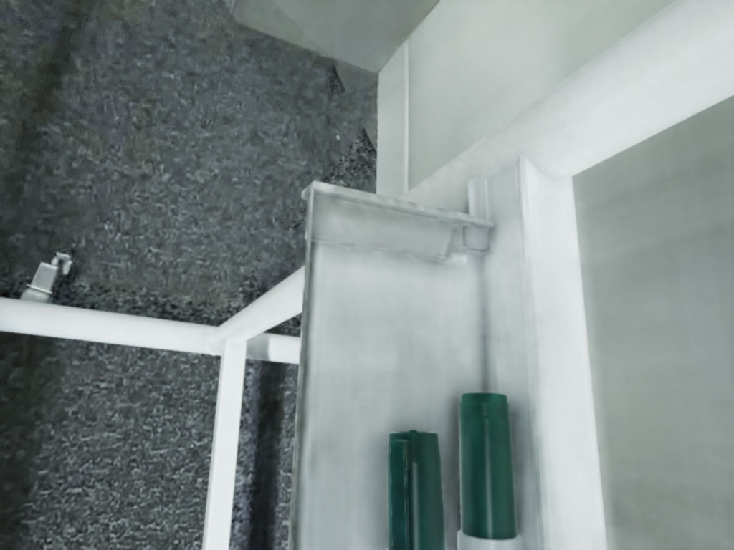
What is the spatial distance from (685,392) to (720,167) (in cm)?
18.4

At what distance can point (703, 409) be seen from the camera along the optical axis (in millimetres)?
414

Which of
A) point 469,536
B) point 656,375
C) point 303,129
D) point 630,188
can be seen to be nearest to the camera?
point 469,536

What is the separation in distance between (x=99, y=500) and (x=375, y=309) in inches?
26.68

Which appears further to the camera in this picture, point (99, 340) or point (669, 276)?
point (99, 340)

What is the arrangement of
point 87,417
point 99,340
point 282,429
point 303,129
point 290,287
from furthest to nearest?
point 303,129
point 282,429
point 87,417
point 99,340
point 290,287

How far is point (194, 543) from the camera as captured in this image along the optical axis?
723 mm

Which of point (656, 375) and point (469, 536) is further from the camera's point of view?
point (656, 375)

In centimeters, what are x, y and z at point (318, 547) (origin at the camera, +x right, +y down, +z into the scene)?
(-1.4, 7.6, 14.8)

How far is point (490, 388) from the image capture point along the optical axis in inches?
7.42

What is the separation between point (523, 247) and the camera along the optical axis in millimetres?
184

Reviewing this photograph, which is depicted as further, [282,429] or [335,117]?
[335,117]

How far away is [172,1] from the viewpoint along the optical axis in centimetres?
90.6

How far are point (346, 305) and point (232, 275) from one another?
69.8cm

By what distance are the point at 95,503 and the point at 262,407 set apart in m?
0.246

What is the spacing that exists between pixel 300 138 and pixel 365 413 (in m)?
0.852

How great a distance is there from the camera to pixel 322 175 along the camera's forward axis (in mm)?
960

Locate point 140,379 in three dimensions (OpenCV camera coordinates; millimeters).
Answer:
(-317, 146, 741)

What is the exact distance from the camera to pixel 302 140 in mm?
958

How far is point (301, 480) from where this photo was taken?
0.150m

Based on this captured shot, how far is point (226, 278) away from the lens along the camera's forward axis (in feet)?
2.731

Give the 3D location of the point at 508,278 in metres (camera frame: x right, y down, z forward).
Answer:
(0.051, 0.001, 0.189)

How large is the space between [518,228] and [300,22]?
35.14 inches
